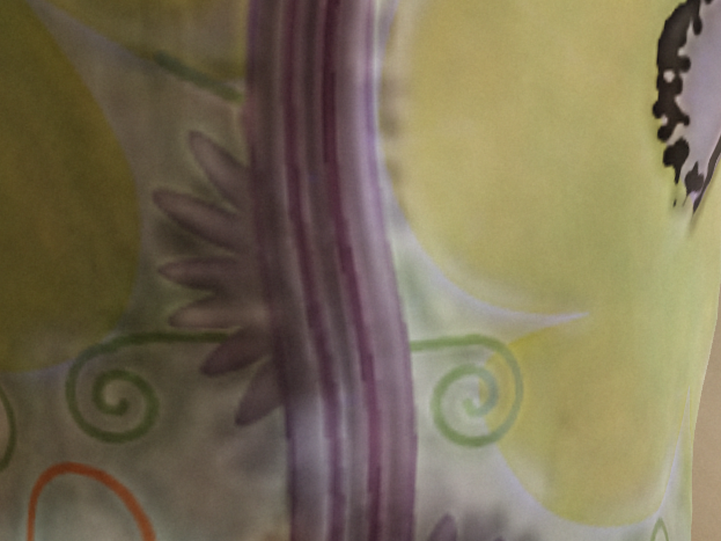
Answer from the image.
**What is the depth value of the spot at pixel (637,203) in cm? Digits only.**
13.9

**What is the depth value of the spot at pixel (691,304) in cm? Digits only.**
15.5

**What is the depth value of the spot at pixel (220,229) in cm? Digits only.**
10.9

